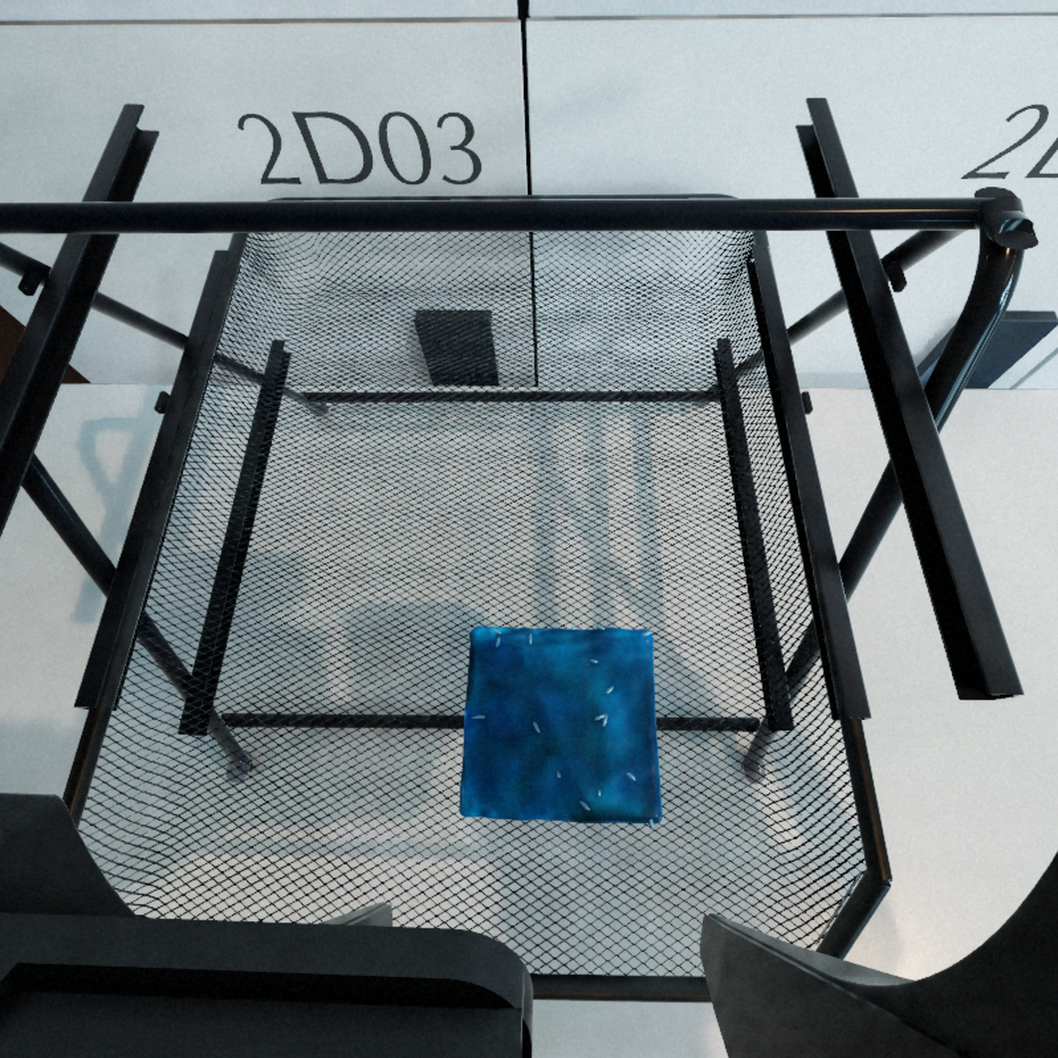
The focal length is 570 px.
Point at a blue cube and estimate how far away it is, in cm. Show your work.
Pixel: (552, 708)
Edge pixels: (464, 718), (656, 729)
Size in pixels = sqrt((656 - 464)**2 + (729 - 718)**2) = 192 px
True size ~ 5.8 cm
Distance = focal length * true size / size in pixels = 570 * 5.8 / 192 = 17.2 cm
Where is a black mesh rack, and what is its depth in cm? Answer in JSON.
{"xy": [94, 237], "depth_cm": 20.8}
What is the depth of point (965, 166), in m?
0.293
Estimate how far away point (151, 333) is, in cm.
24.4
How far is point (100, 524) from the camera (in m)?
0.390
